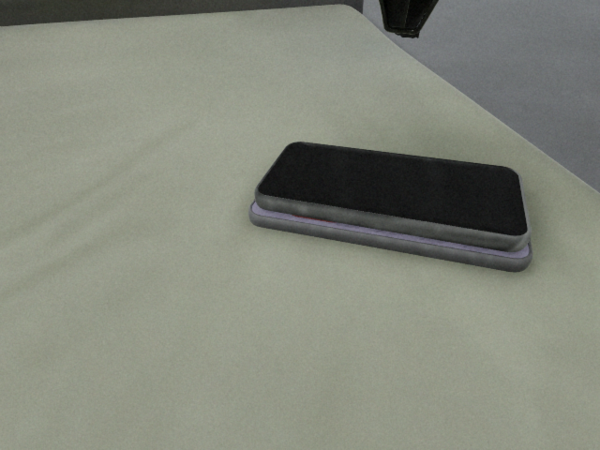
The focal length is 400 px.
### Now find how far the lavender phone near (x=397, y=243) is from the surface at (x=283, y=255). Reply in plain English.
Estimated: 6.4cm.

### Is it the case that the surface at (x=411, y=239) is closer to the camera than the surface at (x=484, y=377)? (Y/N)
N.

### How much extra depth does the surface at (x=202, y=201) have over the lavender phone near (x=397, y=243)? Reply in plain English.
Something like 4.9cm.

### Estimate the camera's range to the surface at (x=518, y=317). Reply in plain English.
Estimated at 18.8cm.

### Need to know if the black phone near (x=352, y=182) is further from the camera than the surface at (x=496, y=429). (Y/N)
Y.

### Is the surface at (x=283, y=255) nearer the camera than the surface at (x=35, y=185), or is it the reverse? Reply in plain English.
It looks like the surface at (x=283, y=255) is nearer.

